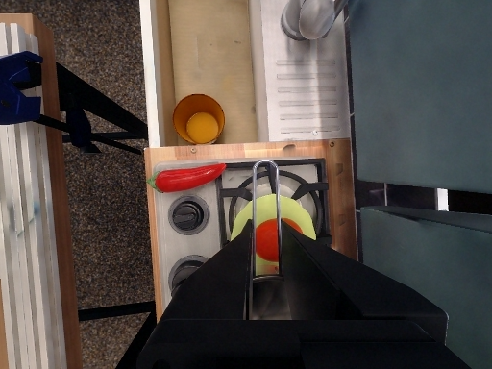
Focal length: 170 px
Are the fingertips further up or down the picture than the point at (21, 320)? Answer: In the picture, the fingertips appear further up.
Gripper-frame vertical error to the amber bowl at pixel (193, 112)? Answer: Move 142mm up.
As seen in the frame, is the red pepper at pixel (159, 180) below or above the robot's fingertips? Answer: The red pepper at pixel (159, 180) appears above the robot's fingertips in the frame.
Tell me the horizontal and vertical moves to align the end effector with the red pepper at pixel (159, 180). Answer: Correction is 107mm left and 29mm up.
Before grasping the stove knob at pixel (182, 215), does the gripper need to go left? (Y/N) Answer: Y
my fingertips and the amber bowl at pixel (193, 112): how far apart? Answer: My estimate: 266mm.
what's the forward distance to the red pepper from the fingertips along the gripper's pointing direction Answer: Close to 65mm.
